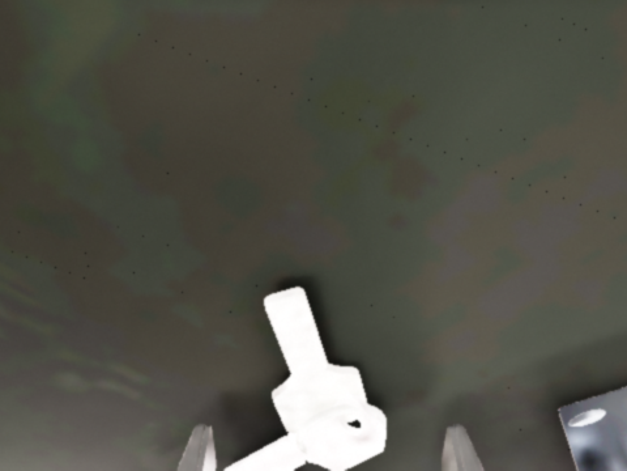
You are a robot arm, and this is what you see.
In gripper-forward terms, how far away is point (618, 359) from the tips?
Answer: 0.7 centimetres
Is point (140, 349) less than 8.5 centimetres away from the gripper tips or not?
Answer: yes
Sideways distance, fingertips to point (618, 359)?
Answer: right 5.6 centimetres
